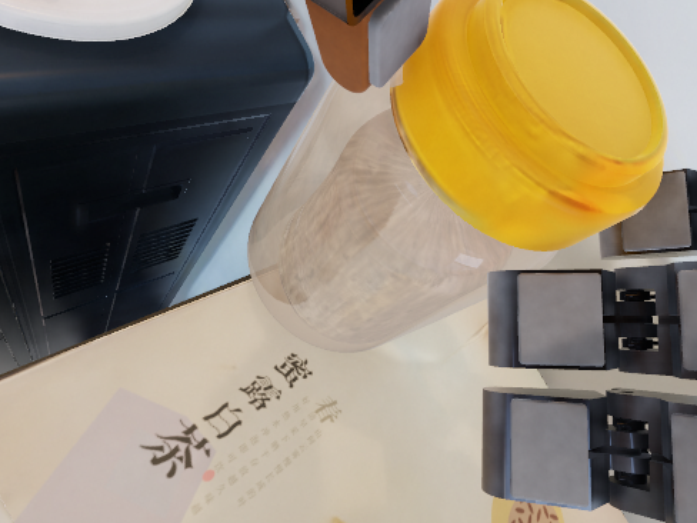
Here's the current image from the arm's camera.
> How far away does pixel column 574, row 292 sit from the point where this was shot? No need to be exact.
0.13 metres
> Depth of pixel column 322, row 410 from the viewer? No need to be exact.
0.25 metres
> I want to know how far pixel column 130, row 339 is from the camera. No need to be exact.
0.22 metres
